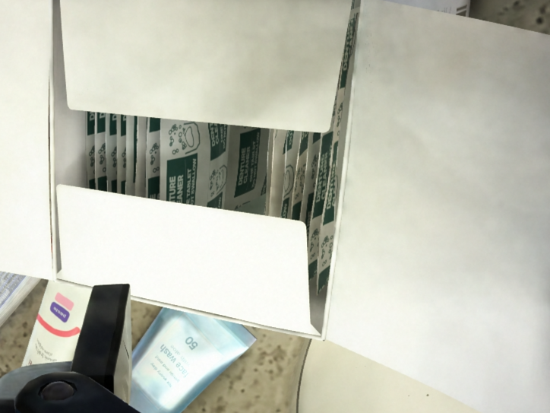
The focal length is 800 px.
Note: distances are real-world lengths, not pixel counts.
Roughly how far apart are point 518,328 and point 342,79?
0.291ft

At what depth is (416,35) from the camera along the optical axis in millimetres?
200

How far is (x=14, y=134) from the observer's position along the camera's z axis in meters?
0.266

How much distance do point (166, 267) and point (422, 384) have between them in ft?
1.026

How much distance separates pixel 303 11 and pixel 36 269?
0.448 ft

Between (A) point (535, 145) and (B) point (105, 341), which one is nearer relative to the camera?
(B) point (105, 341)

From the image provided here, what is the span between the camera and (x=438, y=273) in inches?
8.22

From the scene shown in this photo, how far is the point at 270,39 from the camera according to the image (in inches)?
8.74

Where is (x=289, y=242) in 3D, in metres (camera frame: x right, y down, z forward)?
(0.004, 0.010, 0.234)

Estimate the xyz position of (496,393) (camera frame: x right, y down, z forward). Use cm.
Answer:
(5.5, 4.7, 20.2)

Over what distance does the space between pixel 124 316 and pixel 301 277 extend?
0.105 meters

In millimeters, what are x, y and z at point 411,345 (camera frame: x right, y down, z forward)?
(37, 38, 220)

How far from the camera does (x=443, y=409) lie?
0.532 meters

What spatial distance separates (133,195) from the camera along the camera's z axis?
28.5 cm

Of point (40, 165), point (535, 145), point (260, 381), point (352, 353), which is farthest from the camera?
point (352, 353)

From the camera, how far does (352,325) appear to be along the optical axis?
234 millimetres

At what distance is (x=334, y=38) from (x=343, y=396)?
33.6cm

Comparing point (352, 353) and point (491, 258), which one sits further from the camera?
point (352, 353)

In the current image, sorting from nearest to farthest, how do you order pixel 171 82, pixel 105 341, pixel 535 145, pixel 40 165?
pixel 105 341, pixel 535 145, pixel 171 82, pixel 40 165

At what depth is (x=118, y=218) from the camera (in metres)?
0.260

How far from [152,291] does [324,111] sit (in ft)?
0.294

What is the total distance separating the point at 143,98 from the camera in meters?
0.242
